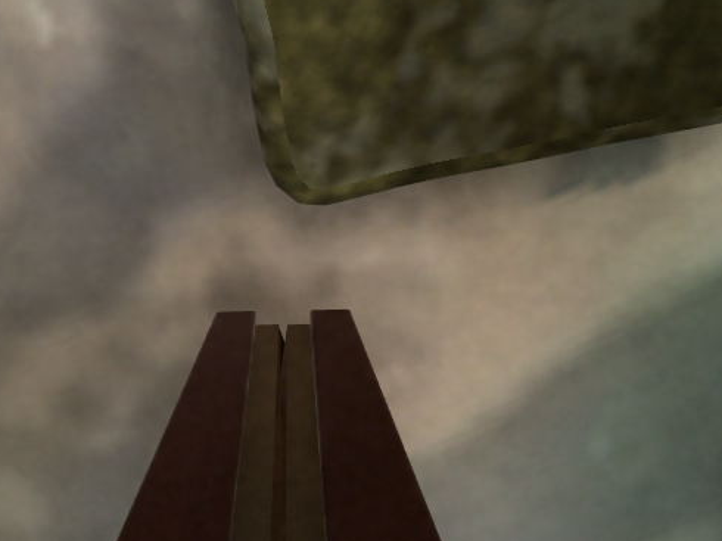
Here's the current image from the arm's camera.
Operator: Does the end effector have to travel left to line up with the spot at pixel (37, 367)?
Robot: yes
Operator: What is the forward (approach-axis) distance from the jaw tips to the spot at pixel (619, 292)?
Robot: Around 3.5 cm to go.
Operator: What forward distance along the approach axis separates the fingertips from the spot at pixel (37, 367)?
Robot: The spot at pixel (37, 367): 3.1 cm.
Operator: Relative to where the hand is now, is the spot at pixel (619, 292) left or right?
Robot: Easy: right.
